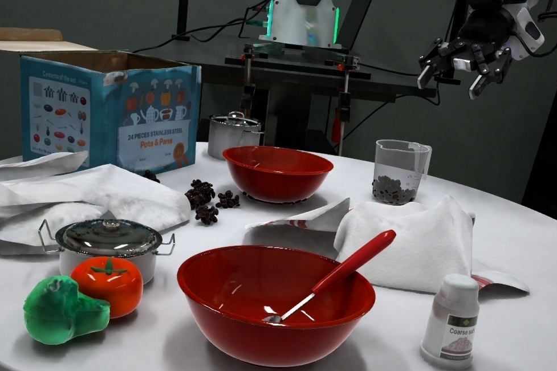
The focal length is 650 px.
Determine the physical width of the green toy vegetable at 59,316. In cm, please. 5 cm
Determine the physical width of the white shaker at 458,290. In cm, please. 4 cm
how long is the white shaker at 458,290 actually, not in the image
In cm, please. 8 cm
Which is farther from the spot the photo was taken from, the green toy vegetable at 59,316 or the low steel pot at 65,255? the low steel pot
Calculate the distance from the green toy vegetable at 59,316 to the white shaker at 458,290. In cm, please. 31 cm
